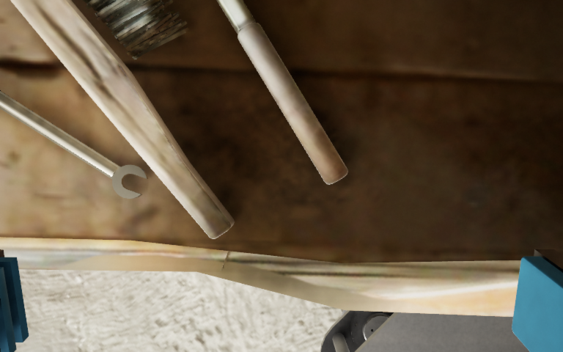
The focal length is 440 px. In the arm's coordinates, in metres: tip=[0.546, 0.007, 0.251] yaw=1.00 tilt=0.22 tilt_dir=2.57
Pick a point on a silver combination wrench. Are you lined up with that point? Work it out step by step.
Silver combination wrench: pixel (60, 139)
Going straight down, the gripper lands at: (277, 205)
Error right in the picture ≈ -0.132 m
Error up in the picture ≈ 0.041 m
Picture right, in the arm's axes = (cos(yaw), sin(yaw)) = (cos(1.00), sin(1.00)) = (0.540, 0.841)
Picture up, in the arm's axes = (-sin(yaw), cos(yaw)) = (-0.841, 0.540)
Move = error right × picture right + error up × picture up = -0.132 × (0.540, 0.841) + 0.041 × (-0.841, 0.540) = (-0.106, -0.089) m
Goal = tip + move = (0.546, 0.007) + (-0.106, -0.089) = (0.440, -0.082) m
Length of the move = √((-0.106)² + (-0.089)²) = 0.138 m
Lined up (within 0.02 m)? 0.138 ≥ 0.02, so no
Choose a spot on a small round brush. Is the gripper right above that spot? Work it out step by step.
Small round brush: pixel (289, 88)
Going straight down, the gripper lands at: (277, 205)
Error right in the picture ≈ 0.007 m
Error up in the picture ≈ 0.071 m
Picture right, in the arm's axes = (cos(yaw), sin(yaw)) = (cos(1.00), sin(1.00)) = (0.540, 0.841)
Picture up, in the arm's axes = (-sin(yaw), cos(yaw)) = (-0.841, 0.540)
Move = error right × picture right + error up × picture up = 0.007 × (0.540, 0.841) + 0.071 × (-0.841, 0.540) = (-0.056, 0.044) m
Goal = tip + move = (0.546, 0.007) + (-0.056, 0.044) = (0.490, 0.051) m
Length of the move = √((-0.056)² + 0.044²) = 0.071 m
Lined up (within 0.02 m)? 0.071 ≥ 0.02, so no
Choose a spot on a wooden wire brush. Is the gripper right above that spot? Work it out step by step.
Wooden wire brush: pixel (152, 147)
Going straight down, the gripper lands at: (277, 205)
Error right in the picture ≈ -0.071 m
Error up in the picture ≈ 0.035 m
Picture right, in the arm's axes = (cos(yaw), sin(yaw)) = (cos(1.00), sin(1.00)) = (0.540, 0.841)
Picture up, in the arm's axes = (-sin(yaw), cos(yaw)) = (-0.841, 0.540)
Move = error right × picture right + error up × picture up = -0.071 × (0.540, 0.841) + 0.035 × (-0.841, 0.540) = (-0.068, -0.041) m
Goal = tip + move = (0.546, 0.007) + (-0.068, -0.041) = (0.478, -0.034) m
Length of the move = √((-0.068)² + (-0.041)²) = 0.079 m
Lined up (within 0.02 m)? 0.079 ≥ 0.02, so no
